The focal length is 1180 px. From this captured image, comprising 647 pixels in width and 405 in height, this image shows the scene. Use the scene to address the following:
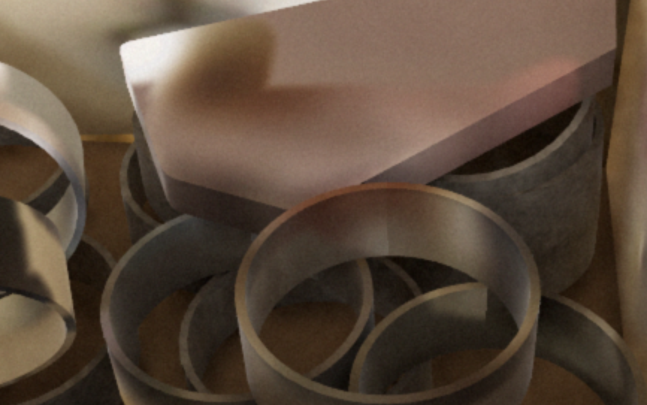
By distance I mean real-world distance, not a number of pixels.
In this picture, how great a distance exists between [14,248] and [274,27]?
13.0 cm

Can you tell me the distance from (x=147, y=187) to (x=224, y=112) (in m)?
0.05

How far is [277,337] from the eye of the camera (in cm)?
42.4

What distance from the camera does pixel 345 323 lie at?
0.43m

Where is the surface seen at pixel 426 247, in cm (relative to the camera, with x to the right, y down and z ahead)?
(3.1, 1.4, 35.9)

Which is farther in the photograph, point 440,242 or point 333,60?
point 333,60

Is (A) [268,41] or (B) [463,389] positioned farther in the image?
(A) [268,41]

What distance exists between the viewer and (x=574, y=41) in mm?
379

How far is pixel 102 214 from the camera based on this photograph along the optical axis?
18.96 inches

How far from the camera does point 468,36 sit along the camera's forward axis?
0.39m

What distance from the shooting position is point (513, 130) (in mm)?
377

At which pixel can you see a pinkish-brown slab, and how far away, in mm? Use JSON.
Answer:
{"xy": [344, 84], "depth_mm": 385}

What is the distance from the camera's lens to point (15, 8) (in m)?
0.47

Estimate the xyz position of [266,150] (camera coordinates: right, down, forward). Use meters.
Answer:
(-0.018, -0.017, 0.375)

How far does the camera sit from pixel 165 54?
0.41 meters

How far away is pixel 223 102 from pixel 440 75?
0.234ft

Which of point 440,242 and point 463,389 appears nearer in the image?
point 463,389

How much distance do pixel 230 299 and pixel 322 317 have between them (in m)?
0.04
